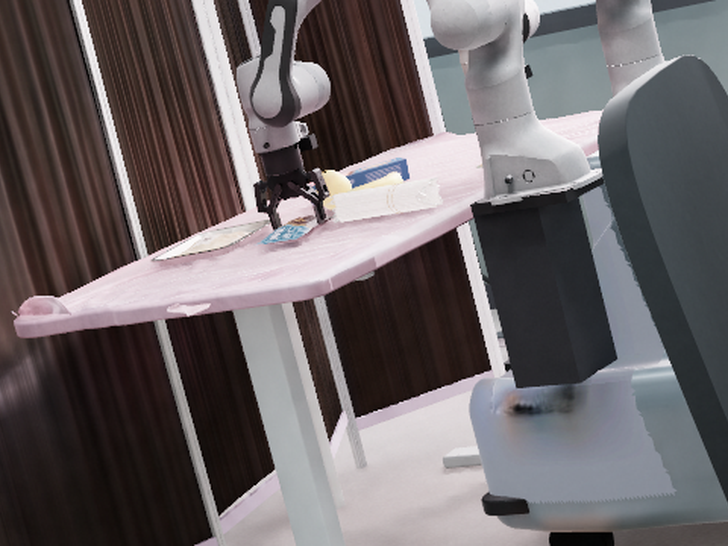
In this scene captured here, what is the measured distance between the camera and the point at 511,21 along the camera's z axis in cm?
420.1

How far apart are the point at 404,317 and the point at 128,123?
1.073m

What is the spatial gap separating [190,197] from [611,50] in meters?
1.005

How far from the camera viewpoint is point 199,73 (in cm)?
512.8

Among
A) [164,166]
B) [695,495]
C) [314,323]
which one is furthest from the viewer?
[314,323]

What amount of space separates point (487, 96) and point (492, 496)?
79.1 centimetres

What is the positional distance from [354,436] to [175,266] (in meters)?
1.200

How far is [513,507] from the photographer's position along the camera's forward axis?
14.437 feet

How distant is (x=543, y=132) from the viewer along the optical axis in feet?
13.764

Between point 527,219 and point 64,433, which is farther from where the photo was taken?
point 64,433

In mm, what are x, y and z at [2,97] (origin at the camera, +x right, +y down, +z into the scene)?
(-702, -340, 4555)

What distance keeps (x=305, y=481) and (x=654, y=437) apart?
667 mm

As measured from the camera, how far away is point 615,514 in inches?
167.78

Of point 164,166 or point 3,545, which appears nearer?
point 3,545

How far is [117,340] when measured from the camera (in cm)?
470.9

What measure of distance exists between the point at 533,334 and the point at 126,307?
28.93 inches

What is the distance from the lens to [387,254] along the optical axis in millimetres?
4149

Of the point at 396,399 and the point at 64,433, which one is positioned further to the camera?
the point at 396,399

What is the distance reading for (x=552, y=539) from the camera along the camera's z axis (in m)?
4.430

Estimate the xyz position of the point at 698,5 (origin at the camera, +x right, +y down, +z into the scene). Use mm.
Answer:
(932, -746, 6531)

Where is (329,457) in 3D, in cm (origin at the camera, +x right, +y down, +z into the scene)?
(-7.7, 41.8, 531.6)

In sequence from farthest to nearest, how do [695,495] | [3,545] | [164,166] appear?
[164,166], [3,545], [695,495]

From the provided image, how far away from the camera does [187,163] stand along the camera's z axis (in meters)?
5.041
